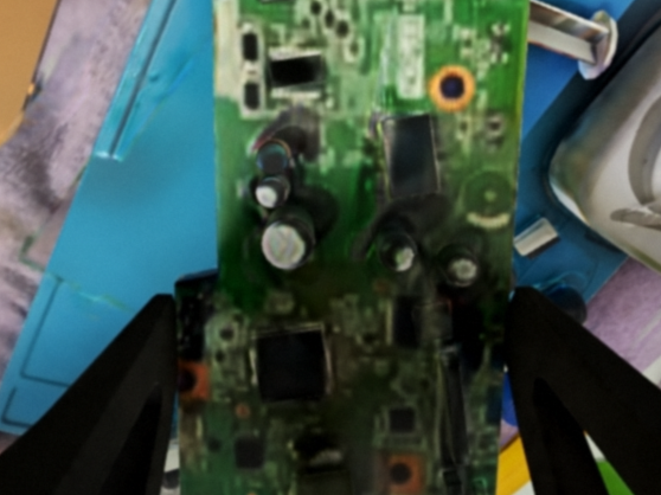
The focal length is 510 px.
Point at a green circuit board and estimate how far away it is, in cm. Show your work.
Position in the image: (339, 15)
Endpoints: (215, 166), (517, 185)
Apparent size = sqrt((517 - 215)^2 + (185 - 166)^2) = 303 px
Physical size: about 5.4 cm
Depth = focal length * physical size / apparent size = 510 * 5.4 / 303 = 9.1 cm
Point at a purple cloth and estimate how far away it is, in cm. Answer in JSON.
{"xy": [18, 200], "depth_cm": 18.3}
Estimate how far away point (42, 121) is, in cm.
17.2
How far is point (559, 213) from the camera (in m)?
0.221
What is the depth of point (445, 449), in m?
0.100
